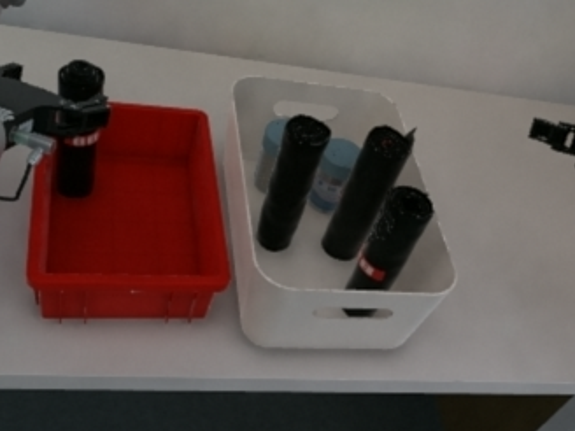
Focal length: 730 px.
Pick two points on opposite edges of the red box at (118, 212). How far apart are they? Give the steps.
Real span: about 17.5 cm
Edge pixels: (29, 212), (222, 212)
Apparent span = 222 - 29 = 193 px
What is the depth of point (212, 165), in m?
0.748
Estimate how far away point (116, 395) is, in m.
1.434
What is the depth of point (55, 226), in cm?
72.9
